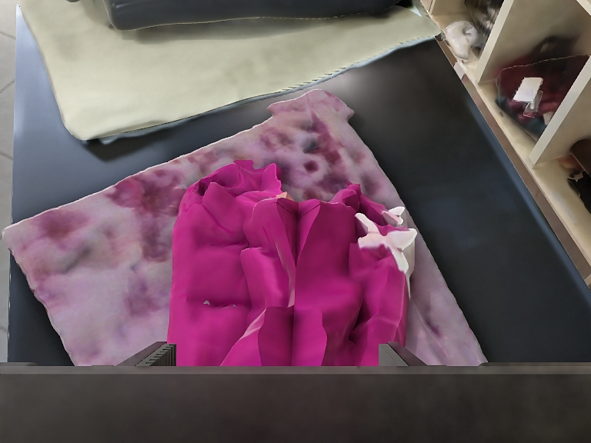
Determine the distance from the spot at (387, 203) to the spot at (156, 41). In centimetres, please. about 23.0 centimetres
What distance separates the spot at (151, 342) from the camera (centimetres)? about 28.7 centimetres
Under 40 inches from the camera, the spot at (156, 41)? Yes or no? yes
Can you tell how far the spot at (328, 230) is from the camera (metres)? about 0.281 metres
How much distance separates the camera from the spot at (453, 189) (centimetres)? about 35.9 centimetres
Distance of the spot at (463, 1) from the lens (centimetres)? about 170.0 centimetres
